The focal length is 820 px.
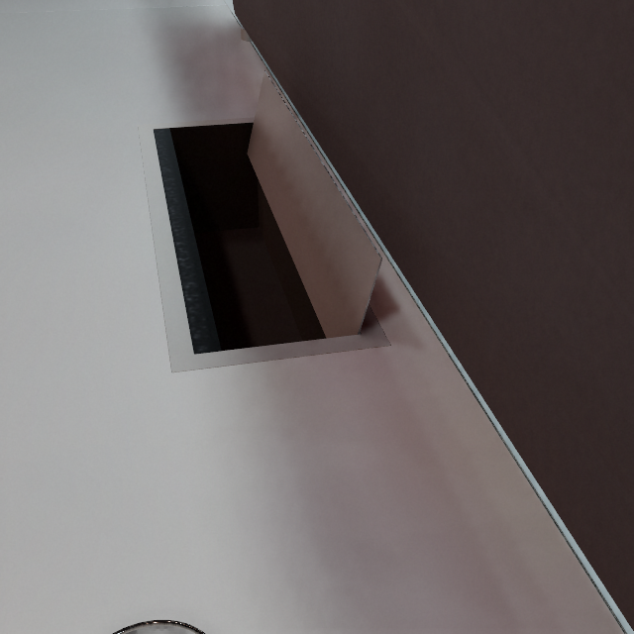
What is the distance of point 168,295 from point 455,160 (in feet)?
0.666

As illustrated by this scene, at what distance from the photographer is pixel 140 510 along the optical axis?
356mm

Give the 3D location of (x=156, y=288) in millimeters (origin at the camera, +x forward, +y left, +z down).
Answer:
(515, 101, -18)

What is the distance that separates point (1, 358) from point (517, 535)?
287 millimetres

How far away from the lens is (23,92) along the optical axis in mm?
846

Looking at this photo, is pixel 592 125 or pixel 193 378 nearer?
pixel 592 125

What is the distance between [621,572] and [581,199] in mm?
131

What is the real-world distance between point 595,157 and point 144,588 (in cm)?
23.2

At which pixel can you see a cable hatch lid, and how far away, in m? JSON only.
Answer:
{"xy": [304, 225], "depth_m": 0.590}

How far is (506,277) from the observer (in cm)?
35.4

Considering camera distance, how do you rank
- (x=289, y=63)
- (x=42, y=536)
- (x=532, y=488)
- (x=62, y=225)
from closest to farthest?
(x=42, y=536)
(x=532, y=488)
(x=62, y=225)
(x=289, y=63)

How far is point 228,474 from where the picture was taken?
37.6 centimetres

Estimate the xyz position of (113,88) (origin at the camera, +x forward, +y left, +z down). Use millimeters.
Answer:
(860, 214, -240)

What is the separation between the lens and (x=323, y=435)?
399mm

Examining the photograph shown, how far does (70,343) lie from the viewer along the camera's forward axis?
0.463 meters

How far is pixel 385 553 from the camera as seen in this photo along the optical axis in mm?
337

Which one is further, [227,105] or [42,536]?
[227,105]

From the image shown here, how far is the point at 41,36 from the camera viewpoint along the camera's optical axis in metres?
1.041
